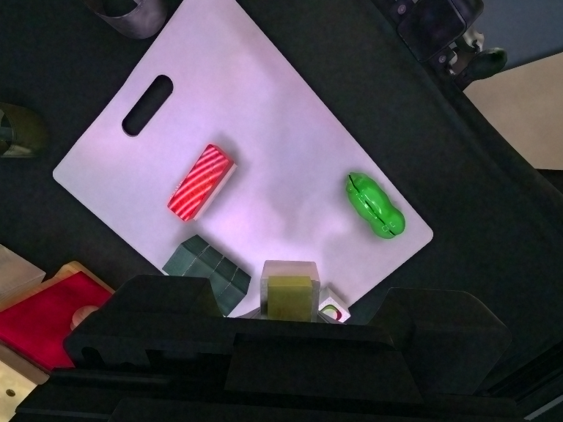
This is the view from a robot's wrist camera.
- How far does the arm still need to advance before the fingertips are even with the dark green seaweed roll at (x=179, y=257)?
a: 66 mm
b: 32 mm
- a: 66 mm
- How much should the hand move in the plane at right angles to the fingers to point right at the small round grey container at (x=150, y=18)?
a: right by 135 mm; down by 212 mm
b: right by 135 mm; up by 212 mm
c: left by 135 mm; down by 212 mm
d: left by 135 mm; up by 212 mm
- d: left by 135 mm; up by 212 mm
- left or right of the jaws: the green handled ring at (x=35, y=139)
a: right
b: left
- b: left
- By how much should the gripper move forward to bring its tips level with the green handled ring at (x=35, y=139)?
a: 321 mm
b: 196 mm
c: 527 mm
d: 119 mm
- d: 119 mm
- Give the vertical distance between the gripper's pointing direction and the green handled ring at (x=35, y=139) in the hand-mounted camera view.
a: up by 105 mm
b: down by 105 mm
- a: up by 105 mm
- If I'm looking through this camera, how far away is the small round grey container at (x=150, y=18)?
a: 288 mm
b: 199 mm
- b: 199 mm
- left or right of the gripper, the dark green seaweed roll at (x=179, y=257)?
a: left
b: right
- a: left
